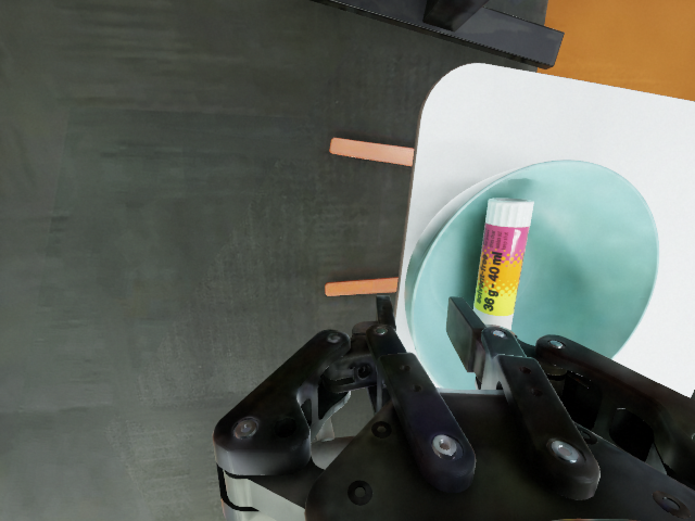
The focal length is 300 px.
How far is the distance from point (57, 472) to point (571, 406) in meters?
1.477

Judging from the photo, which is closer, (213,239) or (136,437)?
(213,239)

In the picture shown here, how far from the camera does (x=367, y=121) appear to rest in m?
0.799

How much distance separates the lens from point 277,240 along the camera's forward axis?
33.72 inches

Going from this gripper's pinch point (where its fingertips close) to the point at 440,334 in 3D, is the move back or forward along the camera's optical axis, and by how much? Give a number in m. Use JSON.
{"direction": "forward", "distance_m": 0.088}

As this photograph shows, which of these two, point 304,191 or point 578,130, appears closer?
point 578,130

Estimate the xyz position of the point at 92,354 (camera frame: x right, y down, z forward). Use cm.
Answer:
(-74.2, 27.4, 87.8)

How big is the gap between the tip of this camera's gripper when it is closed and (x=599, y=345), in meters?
0.165

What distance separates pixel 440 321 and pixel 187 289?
808 mm

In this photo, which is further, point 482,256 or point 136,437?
point 136,437

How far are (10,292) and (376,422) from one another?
115.6 cm

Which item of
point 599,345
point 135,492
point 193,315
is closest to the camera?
point 599,345

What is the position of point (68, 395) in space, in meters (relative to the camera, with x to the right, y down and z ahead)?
(-0.835, 0.405, 0.905)

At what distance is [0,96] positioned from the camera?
681 millimetres

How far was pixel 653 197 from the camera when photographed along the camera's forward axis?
0.858 ft

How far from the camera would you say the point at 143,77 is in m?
0.707

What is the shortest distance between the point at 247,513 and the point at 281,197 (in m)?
0.801

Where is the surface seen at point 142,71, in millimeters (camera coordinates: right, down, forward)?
(-477, -442, 703)

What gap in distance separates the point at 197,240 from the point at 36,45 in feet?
1.726

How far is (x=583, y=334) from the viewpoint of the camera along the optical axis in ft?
0.776

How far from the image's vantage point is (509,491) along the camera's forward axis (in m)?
0.062

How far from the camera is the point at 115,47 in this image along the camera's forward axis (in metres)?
0.684

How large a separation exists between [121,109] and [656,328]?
103.9 centimetres

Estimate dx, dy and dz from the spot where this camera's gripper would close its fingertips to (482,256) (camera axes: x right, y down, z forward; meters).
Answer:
(0.064, -0.031, 0.063)

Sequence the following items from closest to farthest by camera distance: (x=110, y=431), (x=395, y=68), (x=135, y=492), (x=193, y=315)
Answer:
(x=395, y=68) < (x=193, y=315) < (x=110, y=431) < (x=135, y=492)

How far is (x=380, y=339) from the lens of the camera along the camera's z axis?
0.114m

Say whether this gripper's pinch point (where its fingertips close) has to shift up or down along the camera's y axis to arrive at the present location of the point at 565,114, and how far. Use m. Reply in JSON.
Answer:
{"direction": "up", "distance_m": 0.140}
